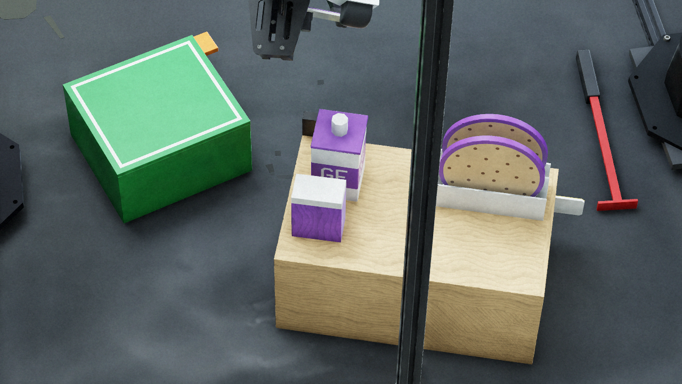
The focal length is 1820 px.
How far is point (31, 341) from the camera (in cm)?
196.7
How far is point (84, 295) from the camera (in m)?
2.005
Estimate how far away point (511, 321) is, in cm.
189.9
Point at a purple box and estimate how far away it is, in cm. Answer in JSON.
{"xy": [328, 204], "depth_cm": 184.7}
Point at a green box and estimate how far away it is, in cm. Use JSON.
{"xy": [146, 154], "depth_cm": 201.4}
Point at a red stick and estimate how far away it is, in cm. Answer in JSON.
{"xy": [582, 62], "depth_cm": 220.6}
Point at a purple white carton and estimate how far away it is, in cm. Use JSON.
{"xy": [327, 137], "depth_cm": 187.4}
